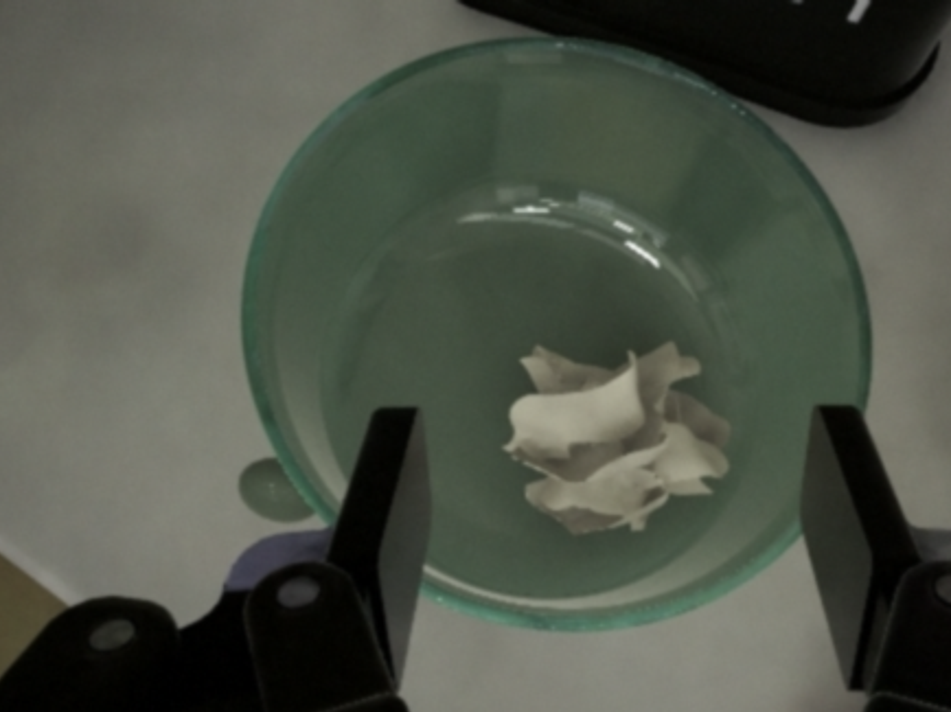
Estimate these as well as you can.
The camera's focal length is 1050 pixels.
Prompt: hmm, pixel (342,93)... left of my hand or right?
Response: Left.

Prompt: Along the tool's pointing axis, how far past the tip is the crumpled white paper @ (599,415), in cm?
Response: 7.5 centimetres.

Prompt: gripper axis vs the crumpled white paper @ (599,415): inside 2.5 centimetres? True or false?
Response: False.

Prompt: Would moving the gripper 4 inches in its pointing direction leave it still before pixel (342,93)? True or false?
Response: True.

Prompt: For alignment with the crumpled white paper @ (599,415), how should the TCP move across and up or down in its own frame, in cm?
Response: 0.1 centimetres to the left / 4.3 centimetres down.

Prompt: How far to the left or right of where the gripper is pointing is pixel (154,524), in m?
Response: 0.120 metres to the left.

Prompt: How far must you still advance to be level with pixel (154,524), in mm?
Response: 87 millimetres.

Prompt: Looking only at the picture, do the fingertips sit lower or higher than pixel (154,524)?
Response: Higher.

